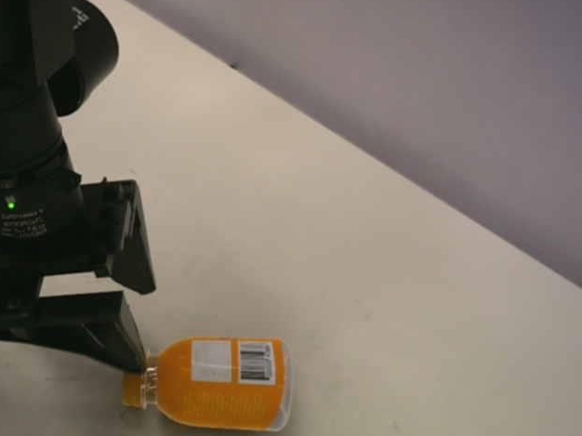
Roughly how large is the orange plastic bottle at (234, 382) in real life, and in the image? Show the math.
Actual size ≈ 10.9 cm
Opposite edges: (134, 377), (291, 385)
Size in the image = √((291 − 134)² + (385 − 377)²) = 157 px
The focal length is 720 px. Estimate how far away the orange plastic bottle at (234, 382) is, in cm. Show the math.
Distance = focal length × actual size / size in the image = 720 × 10.9 / 157 = 50.0 cm
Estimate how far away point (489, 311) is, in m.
0.63
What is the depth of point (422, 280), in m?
0.65
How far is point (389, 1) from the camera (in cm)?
68.2
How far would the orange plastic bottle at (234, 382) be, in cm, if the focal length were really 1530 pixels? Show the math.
Distance = focal length × actual size / size in the image = 1530 × 10.9 / 157 = 106.2 cm
